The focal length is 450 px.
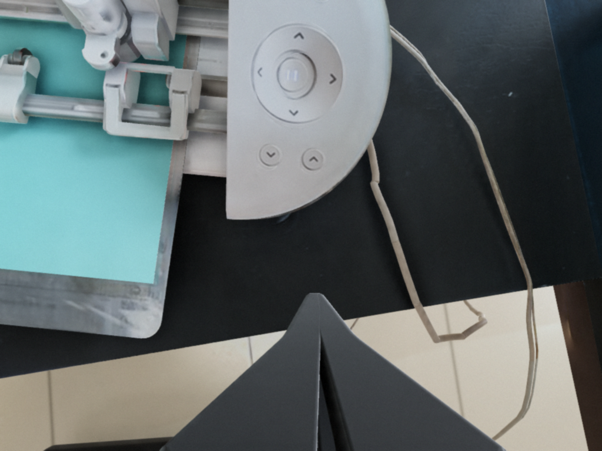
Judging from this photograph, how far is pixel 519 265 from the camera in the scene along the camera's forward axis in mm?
266

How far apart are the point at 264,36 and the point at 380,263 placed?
0.471ft

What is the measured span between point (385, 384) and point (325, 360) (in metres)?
0.014

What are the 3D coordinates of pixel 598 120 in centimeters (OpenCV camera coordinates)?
(18.6, -6.6, 27.9)

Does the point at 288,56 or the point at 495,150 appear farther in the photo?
the point at 495,150

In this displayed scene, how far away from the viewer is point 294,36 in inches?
7.22

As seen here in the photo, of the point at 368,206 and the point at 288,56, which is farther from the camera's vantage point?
the point at 368,206

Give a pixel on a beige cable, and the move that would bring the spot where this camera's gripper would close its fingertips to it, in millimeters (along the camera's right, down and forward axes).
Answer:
(484, 320), offset (130, 45, 197)

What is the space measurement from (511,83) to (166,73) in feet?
0.682

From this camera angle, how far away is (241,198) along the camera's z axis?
21.4cm

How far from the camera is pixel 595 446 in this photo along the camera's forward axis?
31.4 cm

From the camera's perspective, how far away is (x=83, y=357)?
0.257m

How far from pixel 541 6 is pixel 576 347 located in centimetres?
23.5

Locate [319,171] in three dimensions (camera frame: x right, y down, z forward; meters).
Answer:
(0.009, -0.025, 0.207)

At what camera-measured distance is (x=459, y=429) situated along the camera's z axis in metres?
0.058

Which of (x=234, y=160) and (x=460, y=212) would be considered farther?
(x=460, y=212)

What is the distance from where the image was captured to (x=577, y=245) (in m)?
0.268

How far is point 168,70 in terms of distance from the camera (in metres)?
0.220
